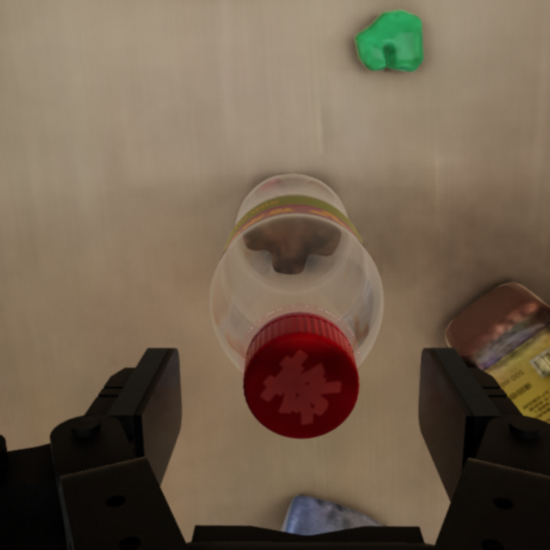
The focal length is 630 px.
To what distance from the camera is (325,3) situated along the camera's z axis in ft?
1.142

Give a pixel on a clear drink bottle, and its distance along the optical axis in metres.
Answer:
(266, 278), 0.188 metres

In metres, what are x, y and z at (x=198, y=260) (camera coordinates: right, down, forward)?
(-0.047, -0.009, 0.389)

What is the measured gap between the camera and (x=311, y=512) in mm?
416

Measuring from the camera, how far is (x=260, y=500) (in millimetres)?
433

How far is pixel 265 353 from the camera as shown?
15.1cm

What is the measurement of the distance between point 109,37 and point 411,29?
168 millimetres

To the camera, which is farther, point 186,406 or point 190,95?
point 186,406

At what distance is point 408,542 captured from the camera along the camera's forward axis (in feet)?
0.273

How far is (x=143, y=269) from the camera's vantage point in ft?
1.283

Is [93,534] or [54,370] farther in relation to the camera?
[54,370]

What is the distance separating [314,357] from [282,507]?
1.038ft

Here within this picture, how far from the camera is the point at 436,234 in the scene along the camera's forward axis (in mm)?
381

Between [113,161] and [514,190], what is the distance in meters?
0.240

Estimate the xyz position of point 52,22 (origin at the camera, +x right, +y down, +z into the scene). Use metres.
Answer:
(-0.126, -0.142, 0.354)

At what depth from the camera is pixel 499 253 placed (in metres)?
0.383

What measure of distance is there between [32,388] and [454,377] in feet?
1.149

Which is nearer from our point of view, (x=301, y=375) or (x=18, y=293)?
(x=301, y=375)
